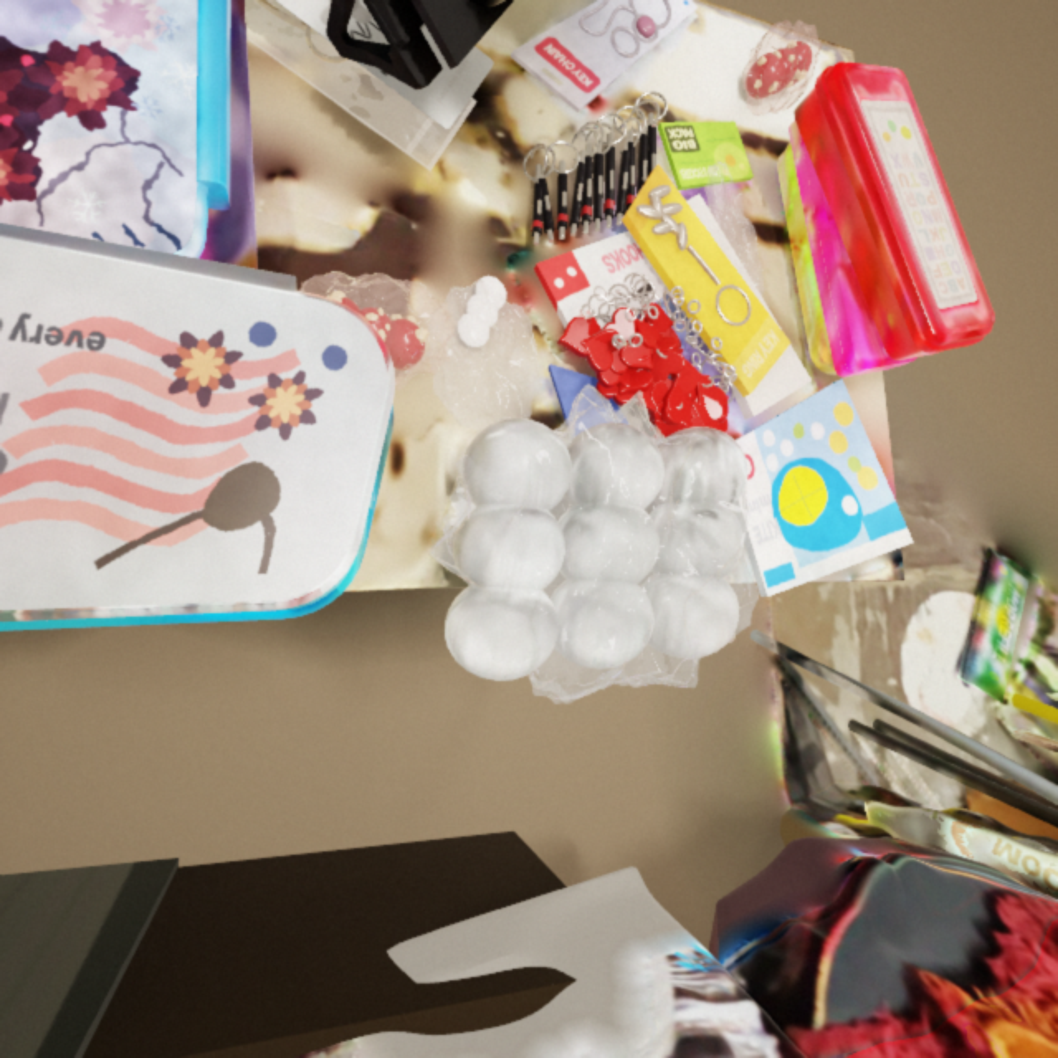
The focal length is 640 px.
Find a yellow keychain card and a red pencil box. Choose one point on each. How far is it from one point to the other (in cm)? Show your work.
Yellow keychain card: pixel (662, 225), depth ≈ 45.7 cm
Red pencil box: pixel (883, 197), depth ≈ 43.4 cm
Difference across the image ≈ 14.6 cm
Depth difference = 45.7 − 43.4 = 2.3 cm
Total distance = √(difference across the image² + depth difference²) = √(14.6² + 2.3²) = 14.8 cm
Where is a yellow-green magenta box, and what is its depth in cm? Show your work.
Position in the image: (805, 270)
Opposite edges: (781, 154), (824, 371)
Apparent size = √((824 − 781)² + (371 − 154)²) = 221 px
Real size ≈ 18.4 cm
Distance from the camera = focal length × real size / apparent size = 640 × 18.4 / 221 = 53.3 cm
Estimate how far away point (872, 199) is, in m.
0.439
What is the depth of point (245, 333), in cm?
25.9
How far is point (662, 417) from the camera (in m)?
0.442
